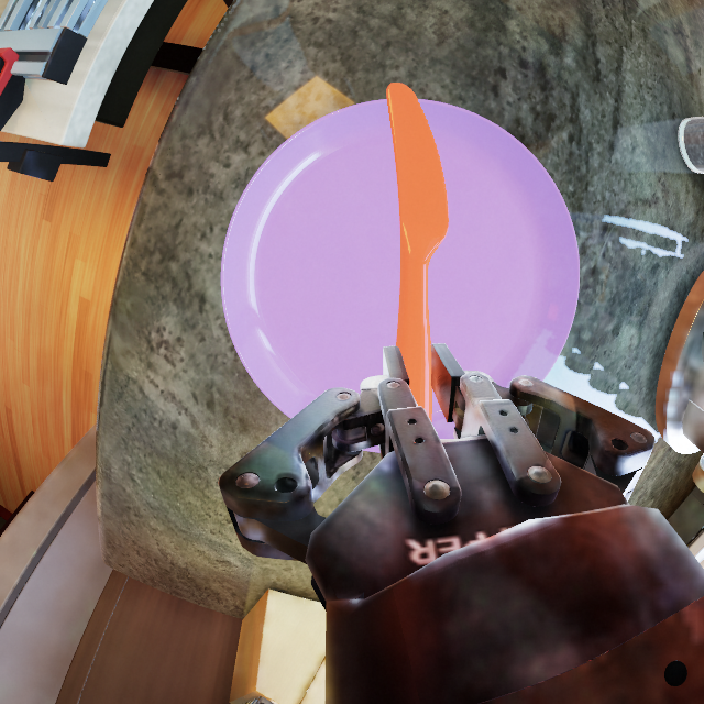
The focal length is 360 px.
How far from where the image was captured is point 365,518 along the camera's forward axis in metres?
0.074

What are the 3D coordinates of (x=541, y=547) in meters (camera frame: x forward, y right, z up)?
(0.036, 0.024, -0.025)

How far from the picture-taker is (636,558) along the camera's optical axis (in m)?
0.030

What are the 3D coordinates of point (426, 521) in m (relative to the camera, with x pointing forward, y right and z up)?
(0.069, 0.016, -0.036)

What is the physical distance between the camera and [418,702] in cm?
2.5

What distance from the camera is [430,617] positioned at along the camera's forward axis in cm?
3.5

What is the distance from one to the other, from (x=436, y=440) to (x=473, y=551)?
0.159ft

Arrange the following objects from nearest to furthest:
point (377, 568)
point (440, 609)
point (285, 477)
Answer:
point (440, 609) → point (377, 568) → point (285, 477)

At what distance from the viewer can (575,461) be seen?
0.106 metres

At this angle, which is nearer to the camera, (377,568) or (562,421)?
(377,568)

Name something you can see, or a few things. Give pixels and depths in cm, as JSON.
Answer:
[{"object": "orange plastic knife", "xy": [418, 248], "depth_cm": 14.7}]

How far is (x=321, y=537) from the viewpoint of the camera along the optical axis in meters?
0.070

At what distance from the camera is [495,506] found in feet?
0.240

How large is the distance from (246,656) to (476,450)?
0.336 meters

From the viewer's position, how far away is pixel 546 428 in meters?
0.120

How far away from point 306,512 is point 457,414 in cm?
7.5

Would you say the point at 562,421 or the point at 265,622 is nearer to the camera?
the point at 562,421

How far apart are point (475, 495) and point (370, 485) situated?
2.6cm
